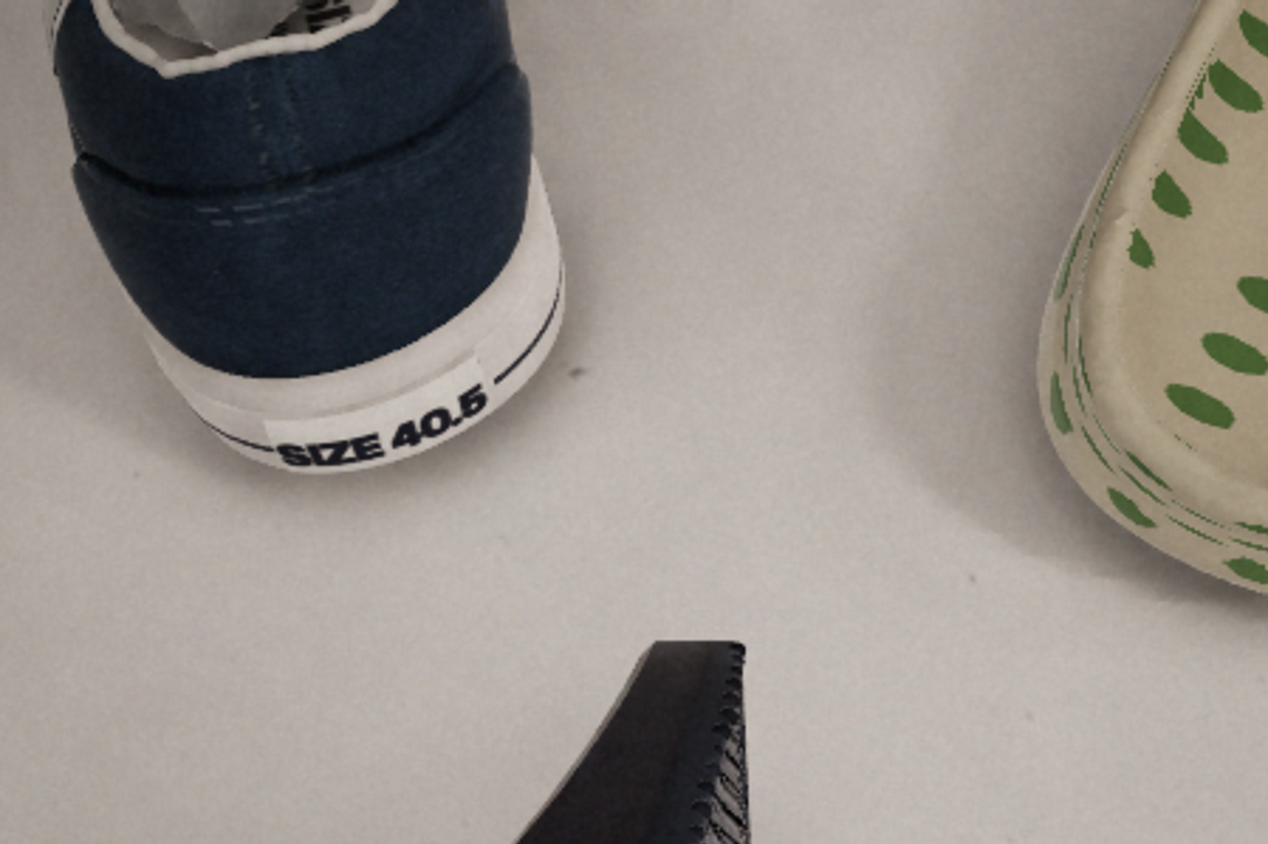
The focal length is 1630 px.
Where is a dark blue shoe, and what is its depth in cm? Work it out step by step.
Location: (419, 269)
Edge pixels: (105, 252), (539, 174)
Span in the image = sqrt((539 - 105)^2 + (252 - 174)^2) = 441 px
Physical span: about 6.4 cm
Depth = focal length * physical span / span in the image = 1630 * 6.4 / 441 = 23.7 cm
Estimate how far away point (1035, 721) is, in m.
0.246
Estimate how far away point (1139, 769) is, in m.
0.242
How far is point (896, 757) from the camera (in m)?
0.244
